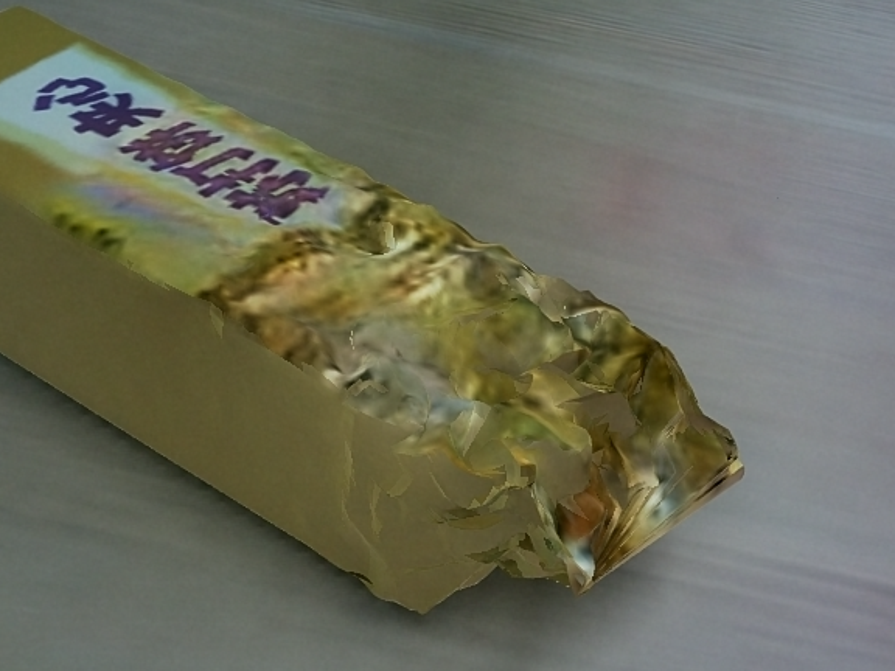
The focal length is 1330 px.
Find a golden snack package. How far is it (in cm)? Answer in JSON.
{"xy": [280, 370], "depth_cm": 23.1}
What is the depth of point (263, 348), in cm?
23.2
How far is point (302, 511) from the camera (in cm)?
24.8
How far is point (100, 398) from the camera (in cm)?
26.8
